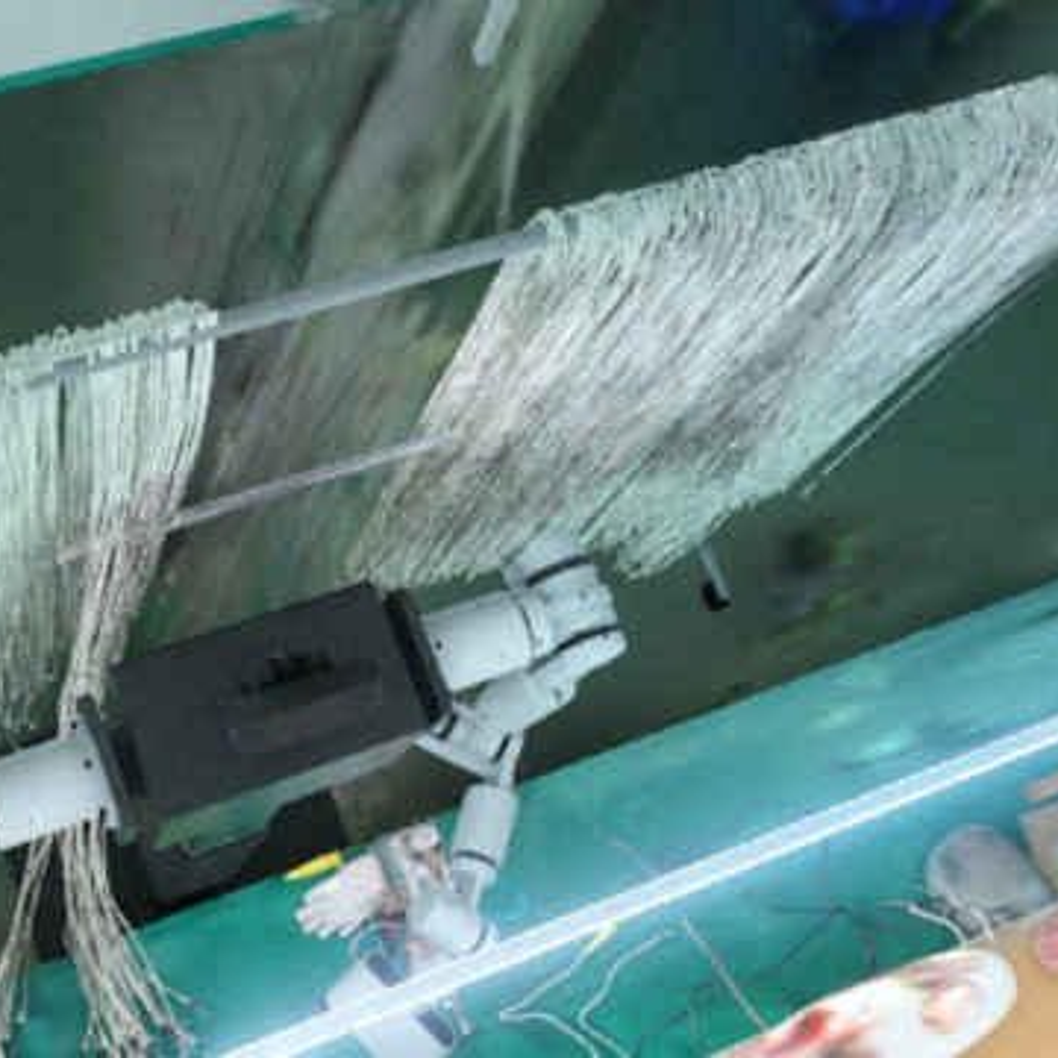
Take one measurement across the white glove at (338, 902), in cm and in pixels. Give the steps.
Actual size: about 15.8 cm
Opposite edges: (307, 934), (379, 862)
Apparent size = sqrt((379 - 307)^2 + (934 - 862)^2) = 102 px
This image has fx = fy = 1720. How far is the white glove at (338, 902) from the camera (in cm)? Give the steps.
Distance = focal length * actual size / apparent size = 1720 * 15.8 / 102 = 266.4 cm
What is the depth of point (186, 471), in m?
2.002
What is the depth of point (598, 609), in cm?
200.9
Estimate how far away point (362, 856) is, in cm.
254.7
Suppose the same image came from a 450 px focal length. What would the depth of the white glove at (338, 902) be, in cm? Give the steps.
Distance = focal length * actual size / apparent size = 450 * 15.8 / 102 = 69.7 cm
